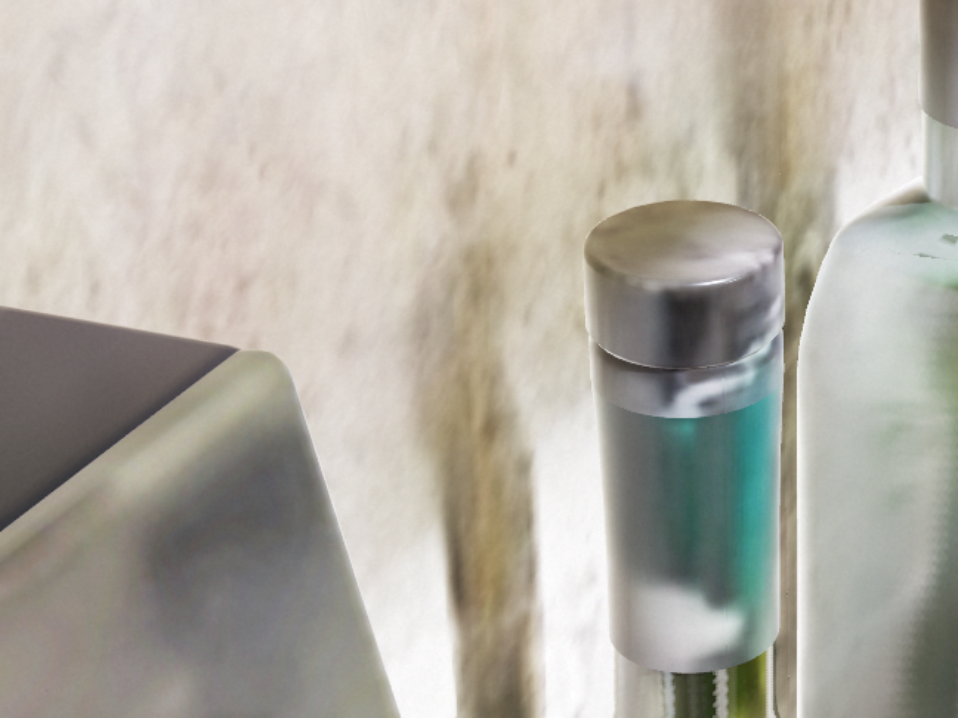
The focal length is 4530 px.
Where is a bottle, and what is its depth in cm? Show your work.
Position in the image: (689, 511)
Edges: (606, 547), (779, 547)
Apparent size = 779 − 606 = 173 px
True size ≈ 2.7 cm
Depth = focal length × true size ÷ apparent size = 4530 × 2.7 ÷ 173 = 70.7 cm
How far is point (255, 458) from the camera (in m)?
0.469
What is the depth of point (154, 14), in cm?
63.6
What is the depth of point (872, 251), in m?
0.800
